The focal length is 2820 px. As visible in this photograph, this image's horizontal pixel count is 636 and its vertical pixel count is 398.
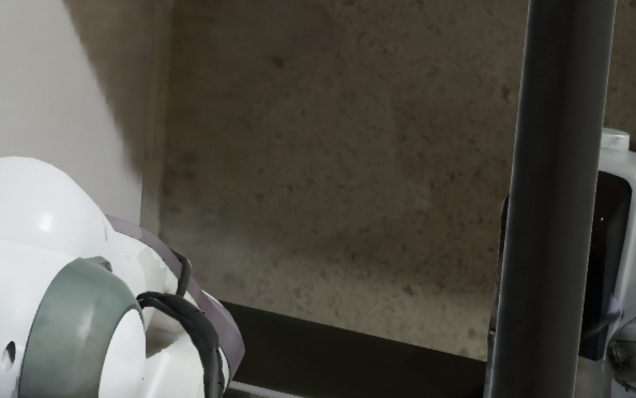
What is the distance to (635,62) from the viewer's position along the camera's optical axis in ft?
7.691

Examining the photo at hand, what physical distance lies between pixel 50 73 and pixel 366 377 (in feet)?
1.716

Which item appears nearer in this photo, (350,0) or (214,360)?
(214,360)

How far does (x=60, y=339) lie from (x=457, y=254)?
1.057 metres

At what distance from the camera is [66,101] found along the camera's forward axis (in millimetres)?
2512

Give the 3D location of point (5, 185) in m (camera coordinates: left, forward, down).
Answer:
(0.173, 1.559, -0.008)

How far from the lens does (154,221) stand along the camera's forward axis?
2638 mm

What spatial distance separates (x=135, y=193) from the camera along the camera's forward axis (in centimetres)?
263.2

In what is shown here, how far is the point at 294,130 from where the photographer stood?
2.537 m

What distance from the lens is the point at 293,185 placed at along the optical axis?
254.7 centimetres

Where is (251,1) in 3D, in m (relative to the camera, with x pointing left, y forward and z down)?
(0.060, 2.540, -0.178)

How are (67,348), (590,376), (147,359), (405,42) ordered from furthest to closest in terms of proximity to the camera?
1. (405,42)
2. (590,376)
3. (147,359)
4. (67,348)

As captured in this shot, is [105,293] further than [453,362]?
No

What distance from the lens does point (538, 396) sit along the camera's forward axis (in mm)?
961

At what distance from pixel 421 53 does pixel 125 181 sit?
1.090 feet

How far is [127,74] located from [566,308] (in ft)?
5.433

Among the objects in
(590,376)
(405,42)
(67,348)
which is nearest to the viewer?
(67,348)

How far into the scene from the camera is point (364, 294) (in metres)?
2.525

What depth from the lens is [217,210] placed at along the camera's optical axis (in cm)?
259.7

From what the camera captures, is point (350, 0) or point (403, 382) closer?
point (403, 382)

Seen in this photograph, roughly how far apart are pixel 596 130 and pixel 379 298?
1577mm

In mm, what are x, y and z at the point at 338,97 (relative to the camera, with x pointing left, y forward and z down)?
(-19, 2506, -90)

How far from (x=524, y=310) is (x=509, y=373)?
0.024 metres
